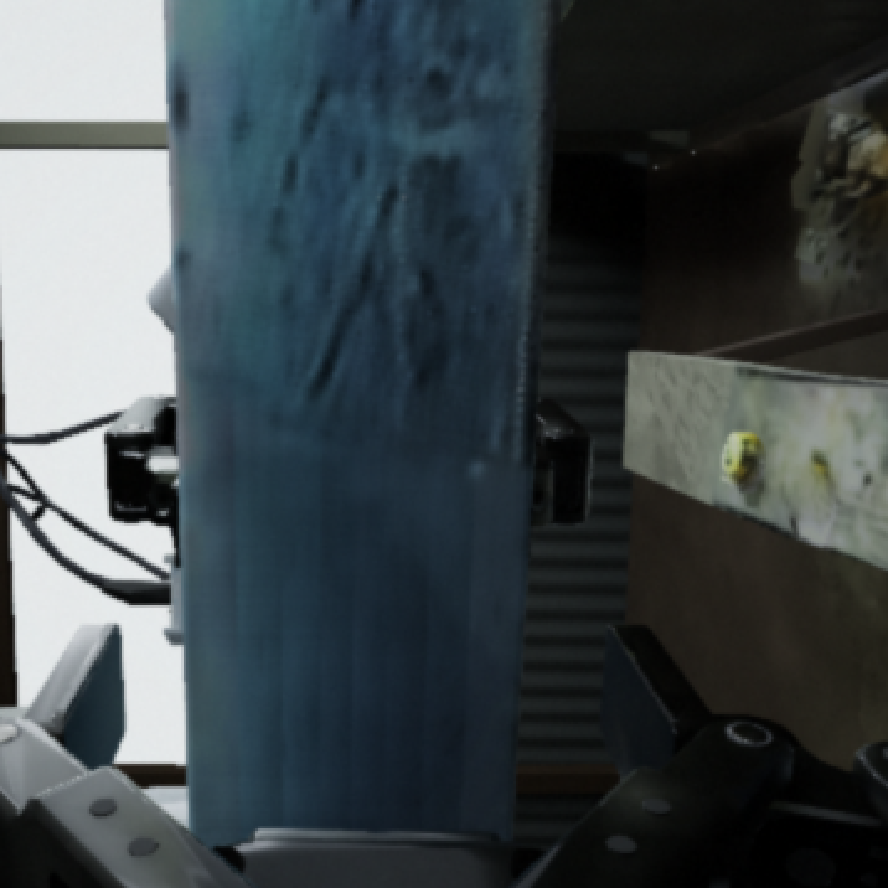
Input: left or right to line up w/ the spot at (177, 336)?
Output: Left.
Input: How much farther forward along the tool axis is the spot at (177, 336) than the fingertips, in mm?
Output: Approximately 25 mm.
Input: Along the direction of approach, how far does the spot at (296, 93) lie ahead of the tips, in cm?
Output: Approximately 2.5 cm.
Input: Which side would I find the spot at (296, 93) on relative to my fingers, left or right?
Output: Left.
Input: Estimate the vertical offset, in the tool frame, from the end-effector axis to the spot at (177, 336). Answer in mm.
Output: Up 56 mm.
